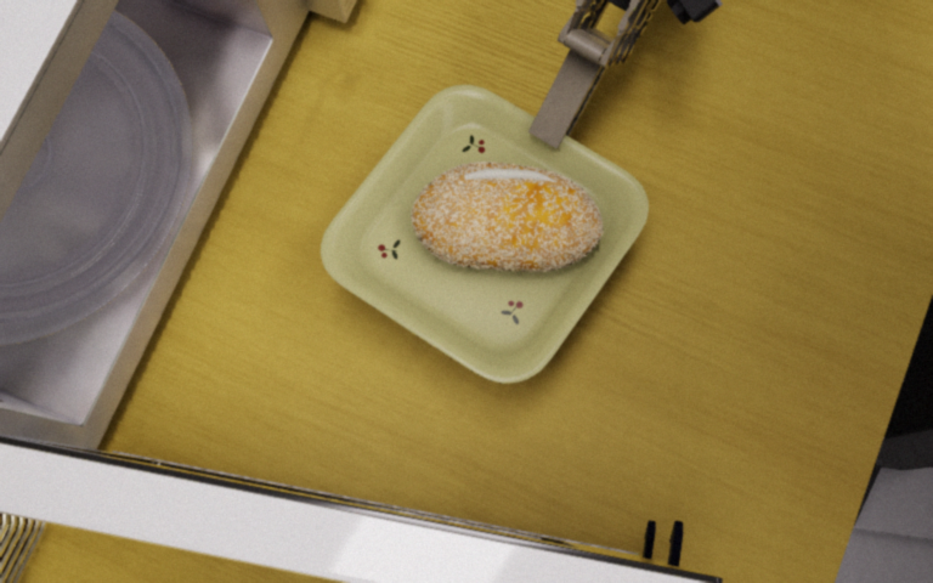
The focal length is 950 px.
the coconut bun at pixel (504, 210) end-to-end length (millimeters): 111
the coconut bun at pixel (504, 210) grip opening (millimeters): 62
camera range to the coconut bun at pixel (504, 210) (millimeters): 536
